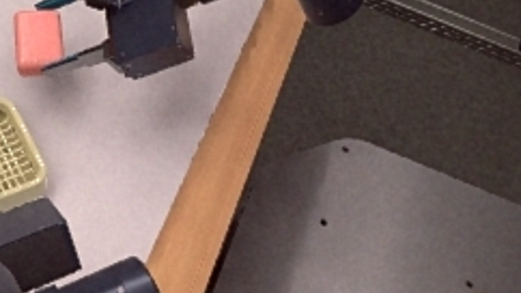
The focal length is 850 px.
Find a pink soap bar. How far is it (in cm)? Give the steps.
Pixel: (33, 46)
Edge pixels: (15, 44), (62, 42)
Size in pixels = √((62 − 15)² + (44 − 42)²) = 47 px
Physical size ≈ 5.3 cm
Depth = focal length × physical size / size in pixels = 850 × 5.3 / 47 = 95.9 cm
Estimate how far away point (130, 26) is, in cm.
90.4
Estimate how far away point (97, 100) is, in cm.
103.9
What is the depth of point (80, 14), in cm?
110.8
